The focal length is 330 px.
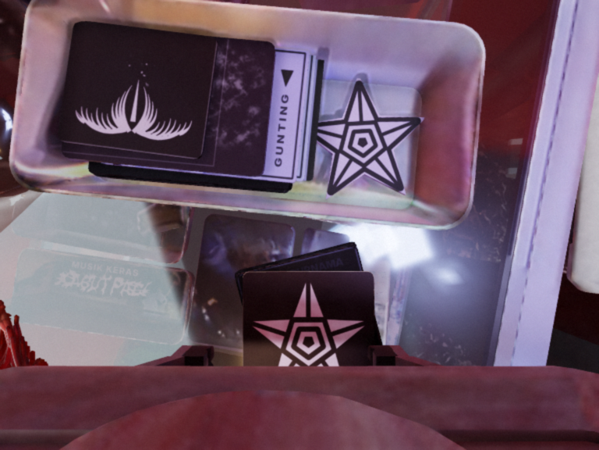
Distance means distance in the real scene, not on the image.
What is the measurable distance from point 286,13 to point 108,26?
85 mm

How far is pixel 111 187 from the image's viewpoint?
158 mm

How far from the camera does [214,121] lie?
6.08 inches

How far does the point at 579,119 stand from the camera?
0.584 feet

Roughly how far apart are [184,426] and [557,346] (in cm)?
49.4

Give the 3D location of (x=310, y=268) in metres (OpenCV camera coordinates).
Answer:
(0.005, 0.022, 0.168)

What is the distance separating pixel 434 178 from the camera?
160 millimetres

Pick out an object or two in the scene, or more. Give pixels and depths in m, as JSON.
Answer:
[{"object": "black sticker cards", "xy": [261, 97], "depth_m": 0.154}]

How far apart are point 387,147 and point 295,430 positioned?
0.162 meters

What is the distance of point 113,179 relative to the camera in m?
0.178

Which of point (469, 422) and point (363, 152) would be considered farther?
point (363, 152)

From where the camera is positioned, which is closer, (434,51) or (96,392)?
(96,392)

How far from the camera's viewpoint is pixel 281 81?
158mm

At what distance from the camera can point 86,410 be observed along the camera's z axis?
81 mm

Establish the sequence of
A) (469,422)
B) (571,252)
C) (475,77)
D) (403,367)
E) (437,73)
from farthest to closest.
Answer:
(571,252) → (437,73) → (475,77) → (403,367) → (469,422)

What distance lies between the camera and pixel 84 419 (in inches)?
3.04

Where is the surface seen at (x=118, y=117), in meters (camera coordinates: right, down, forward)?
(-0.085, -0.050, 0.153)

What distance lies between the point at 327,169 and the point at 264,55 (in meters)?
0.064
